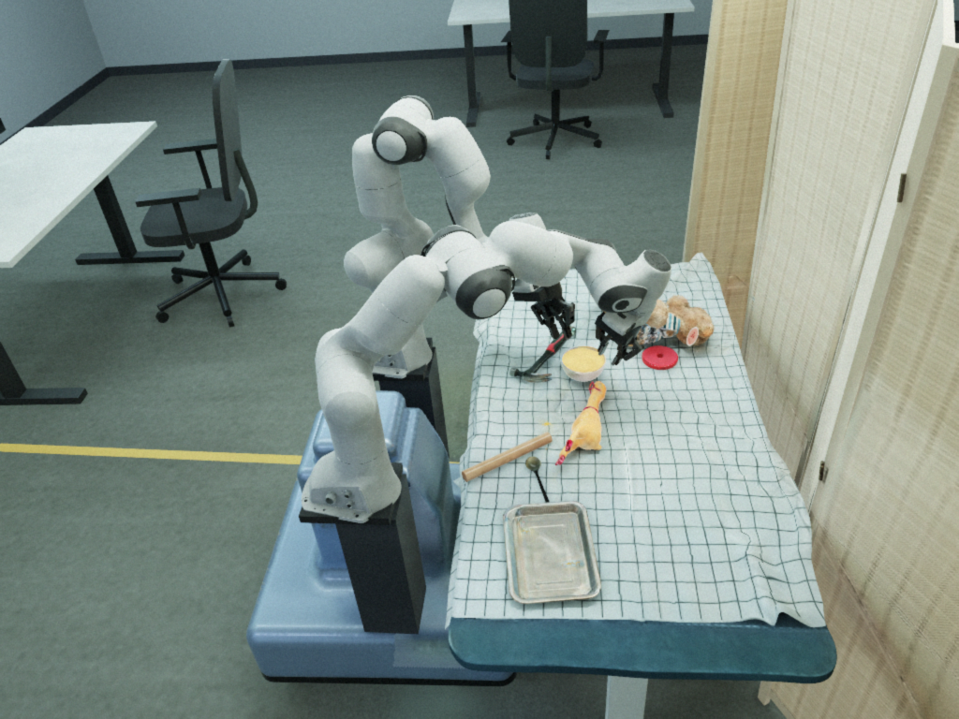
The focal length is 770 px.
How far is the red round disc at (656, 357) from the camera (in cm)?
203.2
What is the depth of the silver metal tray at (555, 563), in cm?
157.5
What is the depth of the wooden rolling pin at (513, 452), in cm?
190.1
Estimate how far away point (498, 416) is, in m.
1.95
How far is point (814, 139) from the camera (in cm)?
189.1
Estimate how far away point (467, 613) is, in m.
1.50
